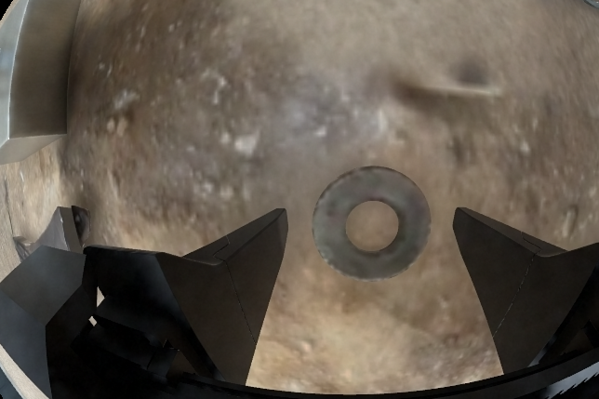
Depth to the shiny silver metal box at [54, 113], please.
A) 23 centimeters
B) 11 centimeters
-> B
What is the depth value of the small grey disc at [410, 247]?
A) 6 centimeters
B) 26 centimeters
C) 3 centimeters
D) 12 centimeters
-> D
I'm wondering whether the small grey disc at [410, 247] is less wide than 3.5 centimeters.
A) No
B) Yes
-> A
